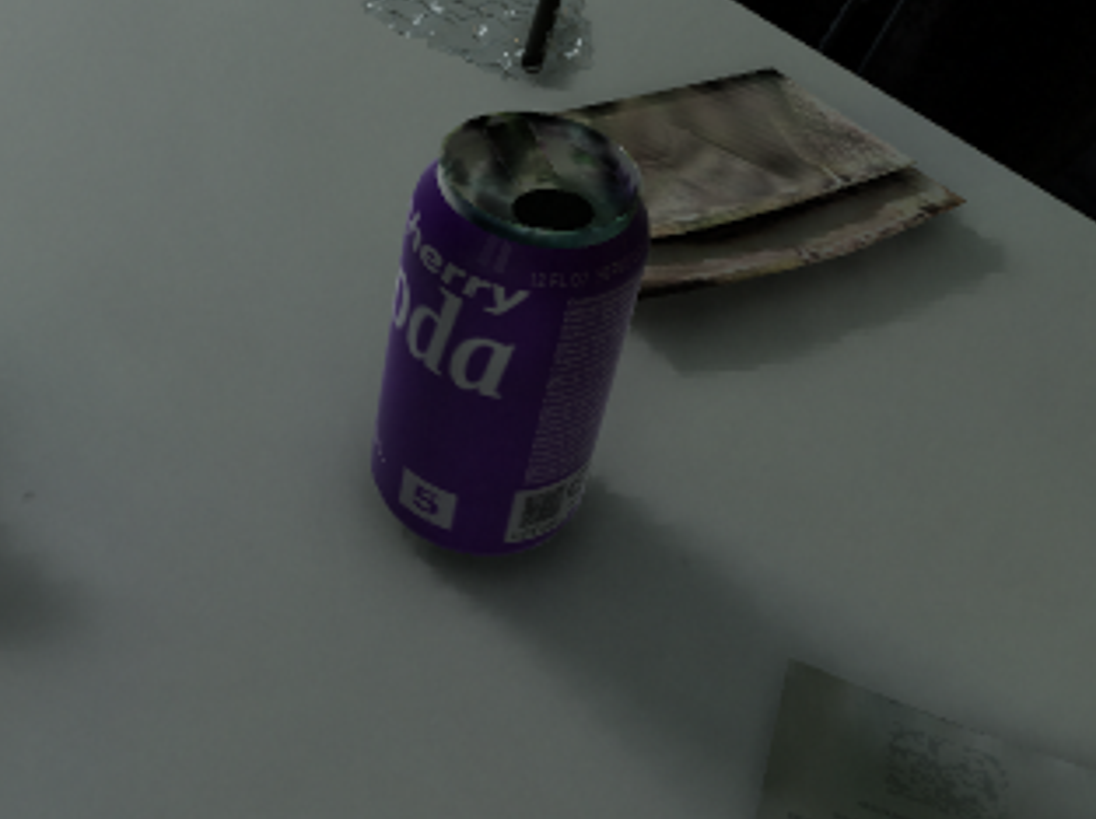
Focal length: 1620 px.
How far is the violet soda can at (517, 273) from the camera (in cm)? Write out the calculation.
True span ~ 12.9 cm
Edge pixels: (449, 549), (557, 115)
Apparent span = sqrt((557 - 449)**2 + (549 - 115)**2) = 447 px
Distance from the camera = focal length * true span / apparent span = 1620 * 12.9 / 447 = 46.8 cm
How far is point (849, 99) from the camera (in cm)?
70.4
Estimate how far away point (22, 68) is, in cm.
65.6
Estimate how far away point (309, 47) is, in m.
0.692
